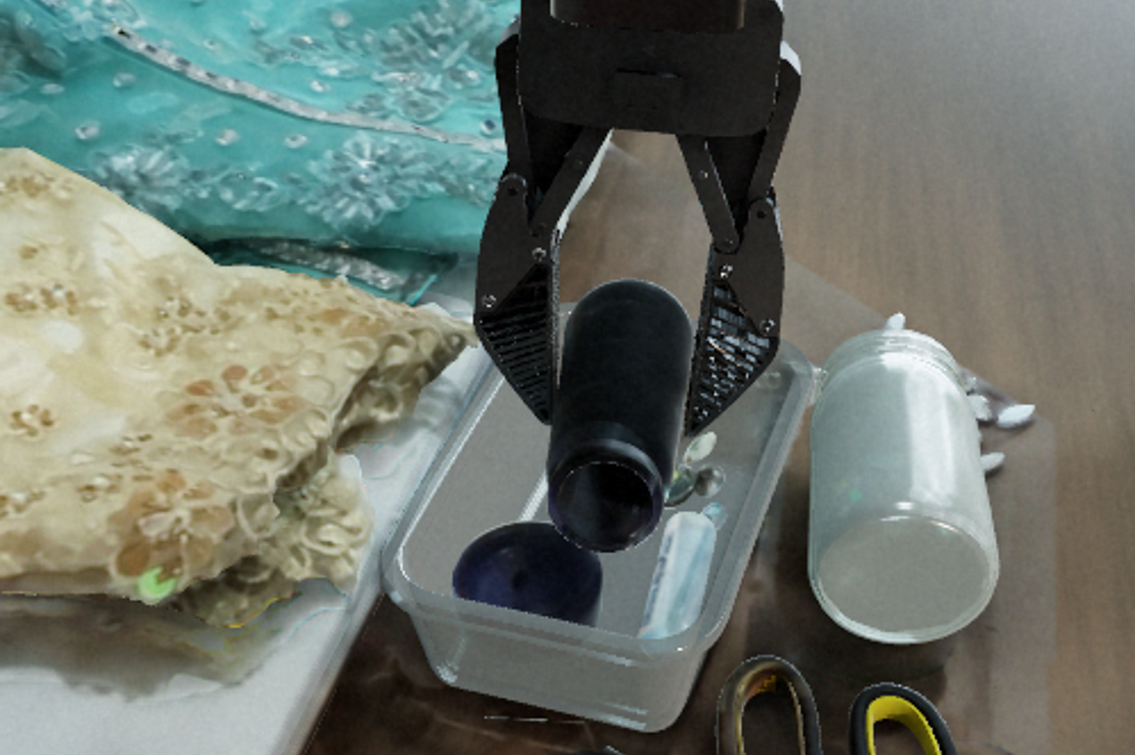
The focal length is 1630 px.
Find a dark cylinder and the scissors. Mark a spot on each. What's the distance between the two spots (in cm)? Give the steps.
Dark cylinder: at (638, 440), depth ≈ 51.7 cm
Scissors: at (774, 678), depth ≈ 56.2 cm
Gap across the image ≈ 9.8 cm
Depth gap = 56.2 − 51.7 = 4.5 cm
Straight-line distance = √(gap across the image² + depth gap²) = √(9.8² + 4.5²) = 10.8 cm
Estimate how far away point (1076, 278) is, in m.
0.784
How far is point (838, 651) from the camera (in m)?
0.585
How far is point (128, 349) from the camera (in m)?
0.572
